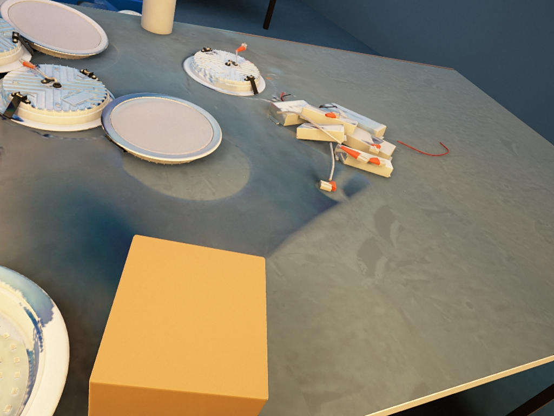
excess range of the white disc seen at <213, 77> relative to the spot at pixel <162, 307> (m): 0.548
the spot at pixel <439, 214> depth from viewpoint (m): 0.743
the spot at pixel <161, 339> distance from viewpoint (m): 0.273
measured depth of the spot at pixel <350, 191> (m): 0.713
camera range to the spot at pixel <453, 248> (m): 0.679
